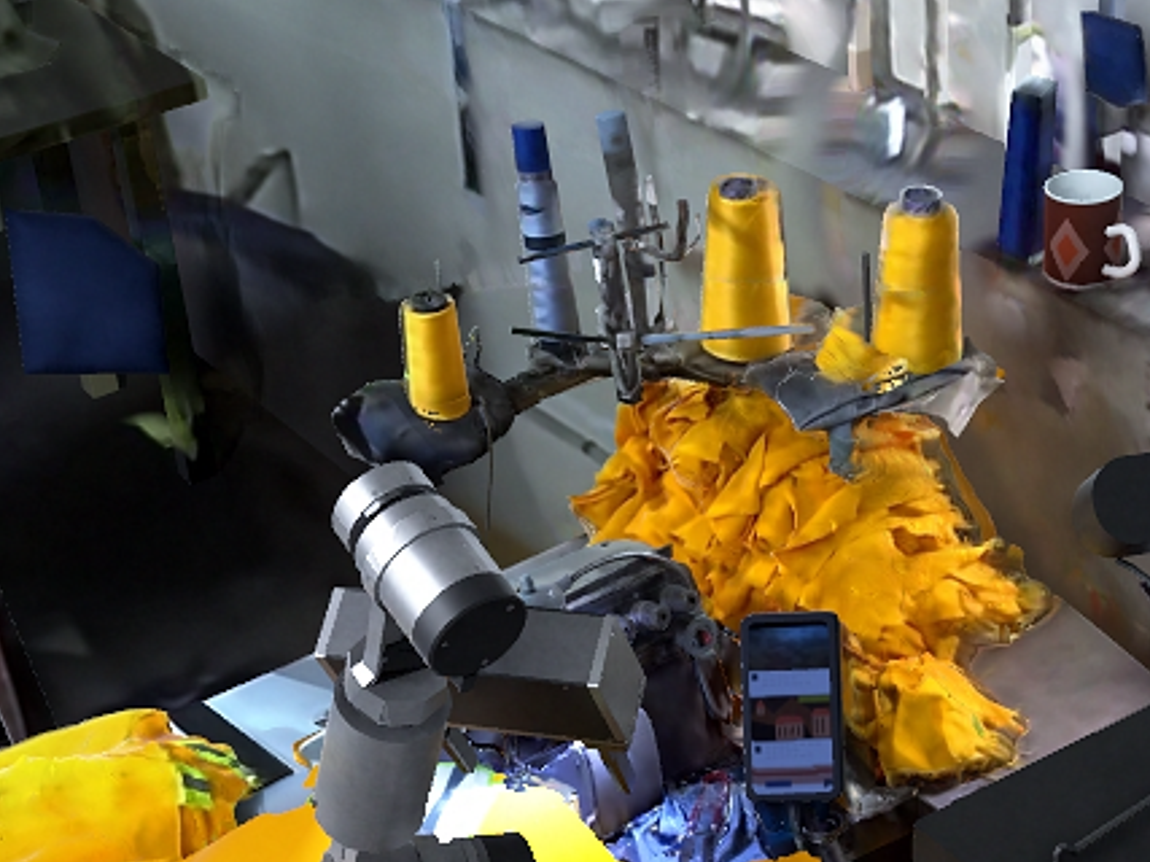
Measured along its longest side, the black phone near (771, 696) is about 0.16 m.
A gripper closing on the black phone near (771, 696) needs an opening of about 0.08 m.
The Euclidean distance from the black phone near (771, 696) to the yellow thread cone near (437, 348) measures 0.42 m.
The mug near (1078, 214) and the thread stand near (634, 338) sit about 0.52 m from each other.
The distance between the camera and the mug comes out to 2.34 m.
